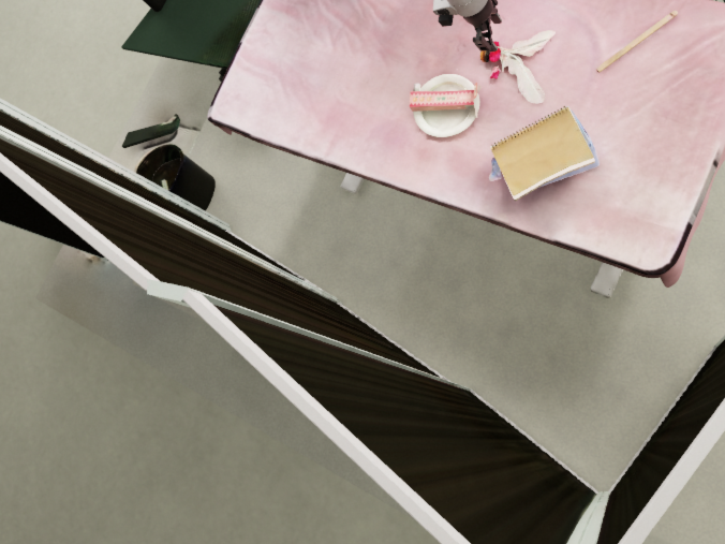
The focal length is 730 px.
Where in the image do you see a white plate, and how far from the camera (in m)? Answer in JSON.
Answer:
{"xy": [459, 117], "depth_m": 1.913}

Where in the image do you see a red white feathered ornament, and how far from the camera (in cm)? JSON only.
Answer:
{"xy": [518, 69], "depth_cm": 187.3}

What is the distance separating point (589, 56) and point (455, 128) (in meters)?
0.38

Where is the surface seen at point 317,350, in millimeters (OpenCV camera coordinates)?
(-70, 123, 1155)

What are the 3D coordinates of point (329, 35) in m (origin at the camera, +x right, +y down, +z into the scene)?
(-0.093, -0.679, 2.105)

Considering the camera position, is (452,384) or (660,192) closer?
(660,192)

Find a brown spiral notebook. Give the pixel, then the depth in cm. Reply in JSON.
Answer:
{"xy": [550, 137], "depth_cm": 171.4}

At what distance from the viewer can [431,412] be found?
1410mm

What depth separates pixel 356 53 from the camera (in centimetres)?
206.3

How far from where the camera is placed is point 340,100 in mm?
2046

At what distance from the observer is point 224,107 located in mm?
2171

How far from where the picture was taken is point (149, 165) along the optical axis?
2.86m

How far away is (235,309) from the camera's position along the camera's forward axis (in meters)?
0.98

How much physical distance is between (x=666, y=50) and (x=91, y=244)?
146.6 centimetres

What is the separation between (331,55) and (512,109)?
558mm

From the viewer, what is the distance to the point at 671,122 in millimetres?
1729

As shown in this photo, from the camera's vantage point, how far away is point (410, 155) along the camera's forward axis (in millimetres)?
1939

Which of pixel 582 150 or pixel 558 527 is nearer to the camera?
pixel 558 527

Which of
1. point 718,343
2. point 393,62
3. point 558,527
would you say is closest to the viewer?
point 558,527

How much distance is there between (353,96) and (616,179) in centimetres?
75.0
